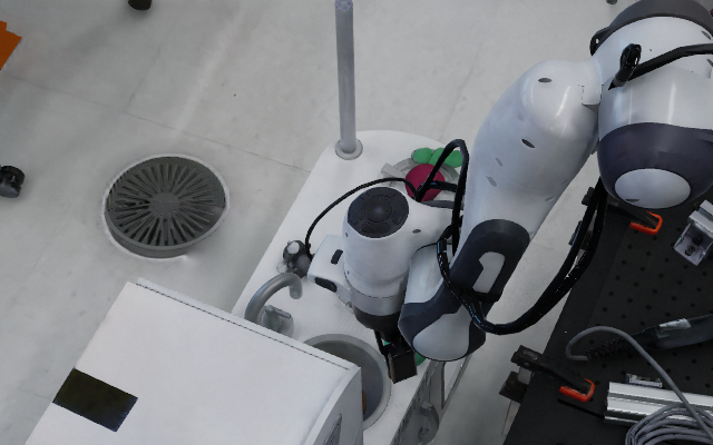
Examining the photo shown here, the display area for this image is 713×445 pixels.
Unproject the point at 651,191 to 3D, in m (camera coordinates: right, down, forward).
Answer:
(0.270, -0.028, 1.385)

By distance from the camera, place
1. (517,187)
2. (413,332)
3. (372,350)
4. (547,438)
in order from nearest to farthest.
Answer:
1. (517,187)
2. (413,332)
3. (547,438)
4. (372,350)

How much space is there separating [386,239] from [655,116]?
41.2 cm

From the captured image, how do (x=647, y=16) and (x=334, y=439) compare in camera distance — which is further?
(x=334, y=439)

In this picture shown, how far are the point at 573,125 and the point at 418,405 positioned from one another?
3.024 ft

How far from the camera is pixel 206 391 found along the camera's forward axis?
1.762 metres

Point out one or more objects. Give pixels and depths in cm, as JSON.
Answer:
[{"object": "white panel", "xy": [339, 409], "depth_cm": 173.6}, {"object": "tap spout", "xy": [265, 296], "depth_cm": 208.1}]

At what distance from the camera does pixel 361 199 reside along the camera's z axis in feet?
5.639

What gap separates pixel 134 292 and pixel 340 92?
566 mm

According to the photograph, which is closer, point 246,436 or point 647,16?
point 647,16

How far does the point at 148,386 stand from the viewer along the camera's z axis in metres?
1.766

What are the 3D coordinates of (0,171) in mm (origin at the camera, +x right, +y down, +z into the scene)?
(-677, -96, 2881)

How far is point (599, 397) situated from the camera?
1877 millimetres

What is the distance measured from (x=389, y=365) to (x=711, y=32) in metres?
0.674

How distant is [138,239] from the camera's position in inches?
111.81

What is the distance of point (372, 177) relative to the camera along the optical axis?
7.782 feet

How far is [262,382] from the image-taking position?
1767mm

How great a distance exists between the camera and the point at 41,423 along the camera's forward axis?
1.743 metres
